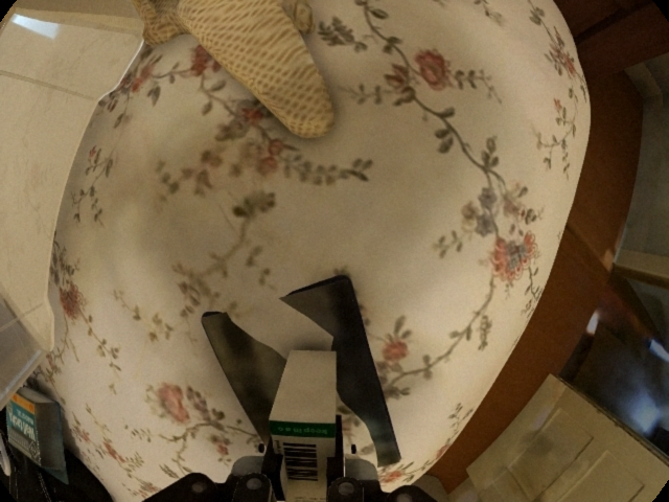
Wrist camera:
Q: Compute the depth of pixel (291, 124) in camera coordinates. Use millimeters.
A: 123 millimeters
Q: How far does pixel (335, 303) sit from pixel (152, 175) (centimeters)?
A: 12.6 centimeters
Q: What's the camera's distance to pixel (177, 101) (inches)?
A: 5.2 inches
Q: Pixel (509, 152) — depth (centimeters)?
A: 13.7 centimeters
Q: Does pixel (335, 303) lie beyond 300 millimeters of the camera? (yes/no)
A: no
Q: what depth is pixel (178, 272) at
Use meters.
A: 0.138 meters
